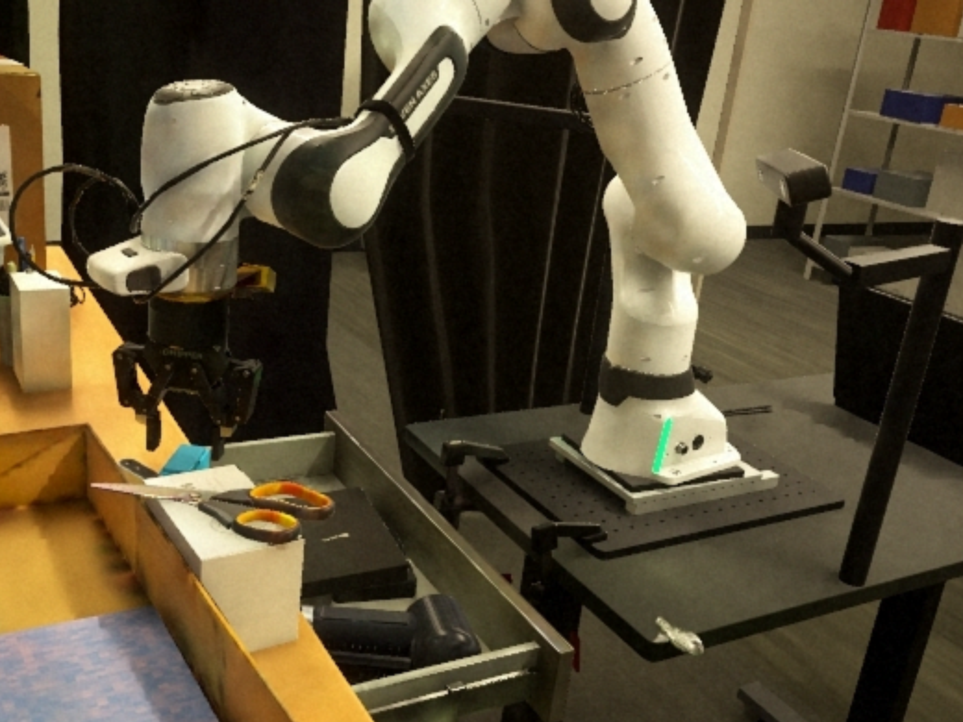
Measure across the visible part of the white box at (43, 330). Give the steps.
Actual size: about 6.6 cm
Edge pixels: (13, 332), (70, 330)
Apparent size = sqrt((70 - 13)^2 + (332 - 330)^2) = 57 px
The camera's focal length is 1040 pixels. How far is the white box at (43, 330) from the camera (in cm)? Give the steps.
Depth = focal length * actual size / apparent size = 1040 * 6.6 / 57 = 120.4 cm
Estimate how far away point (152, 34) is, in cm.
194.1
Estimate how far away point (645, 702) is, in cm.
231.3
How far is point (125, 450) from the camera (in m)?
1.087
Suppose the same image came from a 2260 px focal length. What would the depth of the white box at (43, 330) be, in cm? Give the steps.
Depth = focal length * actual size / apparent size = 2260 * 6.6 / 57 = 261.7 cm
